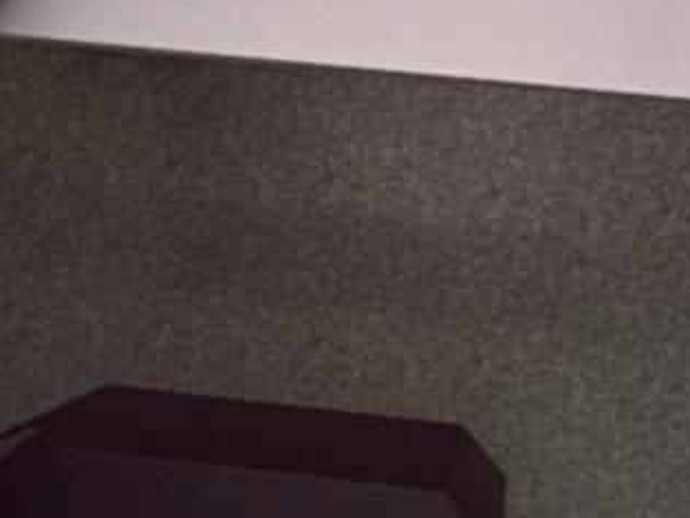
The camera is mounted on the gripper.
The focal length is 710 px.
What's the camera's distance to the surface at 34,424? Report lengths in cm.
86.8 centimetres
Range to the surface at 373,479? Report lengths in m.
0.739 metres
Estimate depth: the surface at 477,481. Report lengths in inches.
31.7 inches
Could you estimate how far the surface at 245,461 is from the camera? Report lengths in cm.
77.6 centimetres
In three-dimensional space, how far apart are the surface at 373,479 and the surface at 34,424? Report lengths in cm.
39.5 centimetres
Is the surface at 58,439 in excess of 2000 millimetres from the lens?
no
